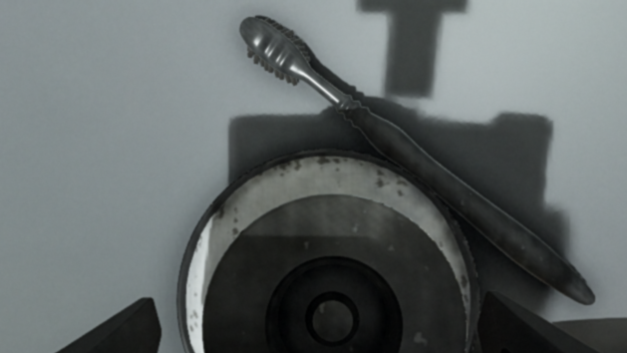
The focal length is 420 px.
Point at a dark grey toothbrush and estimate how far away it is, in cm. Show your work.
Position in the image: (514, 239)
Opposite edges: (241, 22), (590, 288)
Size in the image = √((590 - 241)² + (288 - 22)²) = 439 px
Real size ≈ 18.3 cm
Depth = focal length · real size / size in the image = 420 · 18.3 / 439 = 17.5 cm
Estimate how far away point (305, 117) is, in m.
0.20
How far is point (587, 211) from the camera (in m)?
0.18
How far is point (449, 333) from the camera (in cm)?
9.7
